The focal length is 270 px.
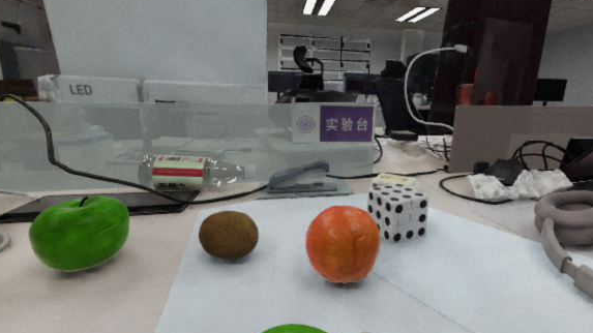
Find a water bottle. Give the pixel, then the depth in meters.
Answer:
[184, 179], 0.529 meters

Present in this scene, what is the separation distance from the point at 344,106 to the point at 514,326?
453 millimetres

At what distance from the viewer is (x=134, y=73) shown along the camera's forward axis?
73.1 cm

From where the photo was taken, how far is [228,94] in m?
0.684

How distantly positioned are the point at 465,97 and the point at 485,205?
284mm

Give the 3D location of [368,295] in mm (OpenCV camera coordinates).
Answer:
(73, 125, 258)

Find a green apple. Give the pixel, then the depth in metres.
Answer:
[93,234], 0.310 metres

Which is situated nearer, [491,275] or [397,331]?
[397,331]

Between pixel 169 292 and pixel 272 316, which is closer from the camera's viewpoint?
pixel 272 316

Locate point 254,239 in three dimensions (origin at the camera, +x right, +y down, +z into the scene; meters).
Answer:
(-0.043, 0.082, 0.319)

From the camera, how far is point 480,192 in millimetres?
465

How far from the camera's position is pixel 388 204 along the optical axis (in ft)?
1.083

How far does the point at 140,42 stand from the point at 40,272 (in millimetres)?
562

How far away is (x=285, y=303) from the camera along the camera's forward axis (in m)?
0.258

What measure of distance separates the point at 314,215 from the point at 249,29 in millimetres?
476

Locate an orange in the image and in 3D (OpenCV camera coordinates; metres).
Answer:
(345, 258), at (0.047, 0.082, 0.242)

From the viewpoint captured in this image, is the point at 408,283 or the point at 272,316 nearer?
the point at 272,316

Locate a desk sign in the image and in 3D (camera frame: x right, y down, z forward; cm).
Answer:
(337, 128), at (9.6, -8.2, 57.7)

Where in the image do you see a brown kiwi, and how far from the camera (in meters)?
[221,238], 0.308 meters

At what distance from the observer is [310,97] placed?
0.761 m

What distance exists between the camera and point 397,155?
0.821m

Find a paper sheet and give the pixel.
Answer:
(525, 318)

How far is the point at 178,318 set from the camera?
0.254 meters
